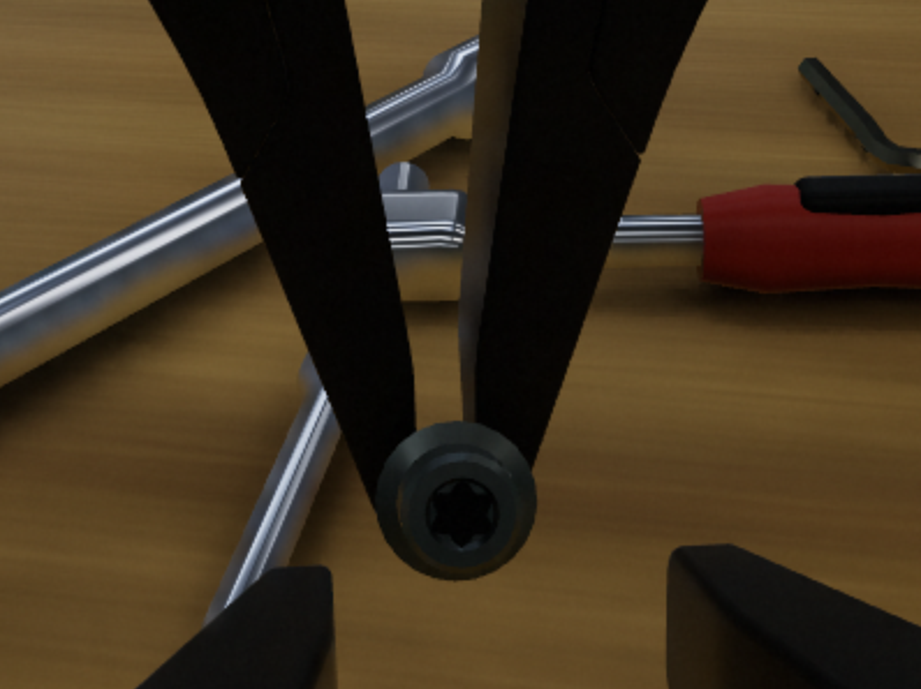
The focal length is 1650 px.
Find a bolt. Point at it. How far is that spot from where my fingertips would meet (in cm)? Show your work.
Where the fingertips would meet: at (499, 634), depth ≈ 10.9 cm
Bolt: at (484, 498), depth ≈ 12.8 cm
Ahead = object depth − fingertip depth = 12.8 − 10.9 = 1.9 cm
Right of the fingertips ≈ 0.1 cm
Down from the fingertips ≈ -0.7 cm
Total distance = √(ahead² + right² + down²) = √(1.9² + 0.1² + (-0.7)²) = 2.0 cm
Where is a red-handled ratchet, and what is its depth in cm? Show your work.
Pixel: (801, 218)
Edges: (869, 176), (870, 286)
Span in the image = √((870 − 869)² + (286 − 176)²) = 110 px
Real span ≈ 2.1 cm
Depth = focal length × real span ÷ span in the image = 1650 × 2.1 ÷ 110 = 31.5 cm
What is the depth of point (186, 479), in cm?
27.2
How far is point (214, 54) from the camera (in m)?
0.12
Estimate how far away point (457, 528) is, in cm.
12.8
